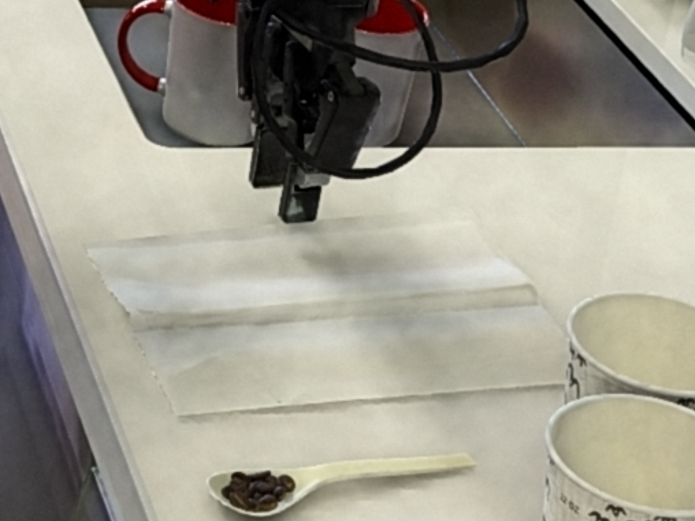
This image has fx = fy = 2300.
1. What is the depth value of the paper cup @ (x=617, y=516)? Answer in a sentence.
I'd say 0.92 m.
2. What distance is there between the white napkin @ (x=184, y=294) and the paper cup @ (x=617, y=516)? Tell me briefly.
Estimated: 0.38 m.
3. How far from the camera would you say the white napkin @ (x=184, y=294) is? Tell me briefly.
1.23 m from the camera.
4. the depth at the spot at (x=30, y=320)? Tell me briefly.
Estimated at 1.39 m.
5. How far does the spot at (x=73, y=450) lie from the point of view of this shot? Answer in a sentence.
Its depth is about 1.32 m.
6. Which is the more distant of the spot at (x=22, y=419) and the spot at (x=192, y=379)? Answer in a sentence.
It's the spot at (x=22, y=419).
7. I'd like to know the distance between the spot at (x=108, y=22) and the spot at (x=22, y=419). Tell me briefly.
Close to 0.58 m.
